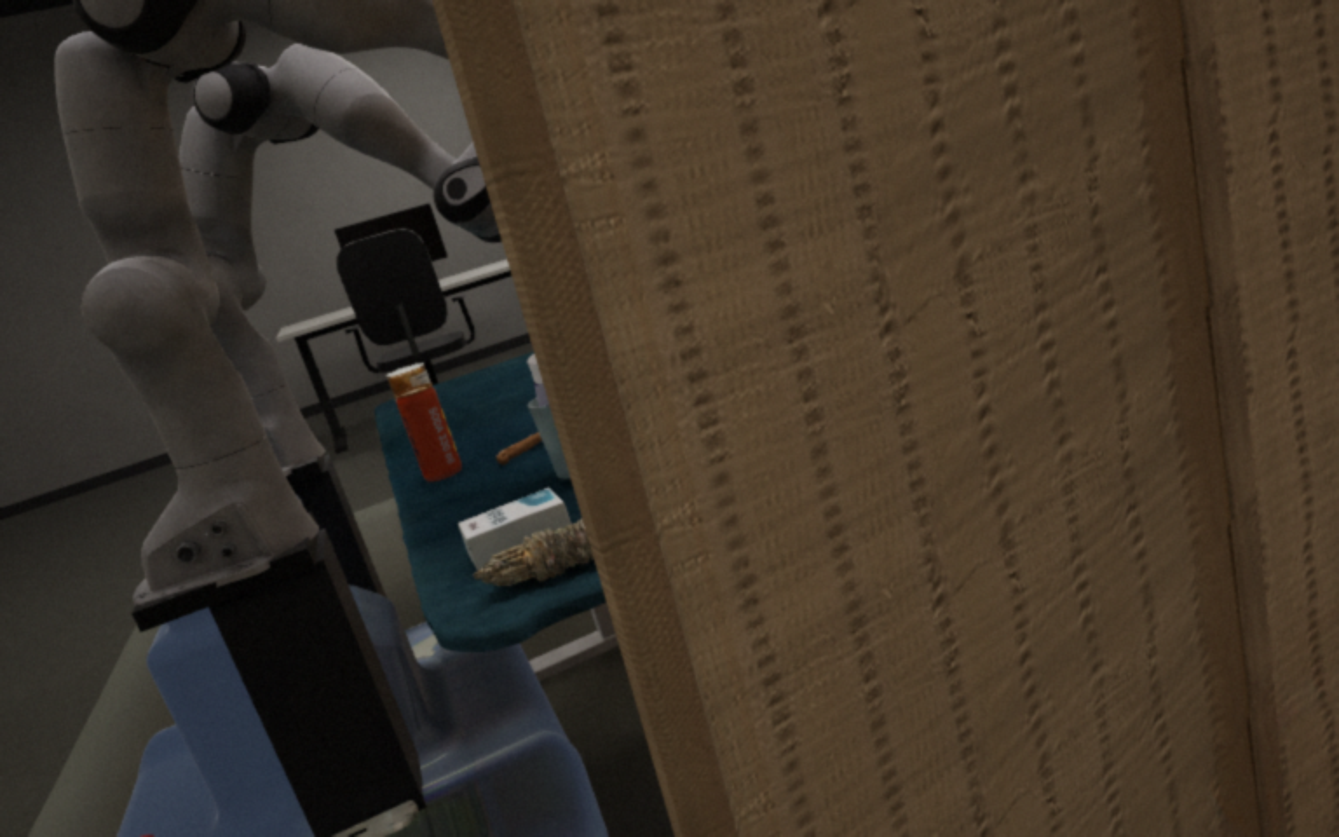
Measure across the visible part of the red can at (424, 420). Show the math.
True span ≈ 14.0 cm
Edge pixels: (412, 387), (445, 477)
Apparent span = sqrt((445 - 412)^2 + (477 - 387)^2) = 96 px
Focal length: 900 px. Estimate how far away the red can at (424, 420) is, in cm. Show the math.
Depth = focal length * true span / apparent span = 900 * 14.0 / 96 = 131.2 cm
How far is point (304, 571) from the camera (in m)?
1.122
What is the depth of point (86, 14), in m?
0.910
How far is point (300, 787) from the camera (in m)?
1.167
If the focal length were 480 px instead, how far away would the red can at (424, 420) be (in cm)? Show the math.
Depth = focal length * true span / apparent span = 480 * 14.0 / 96 = 70.0 cm
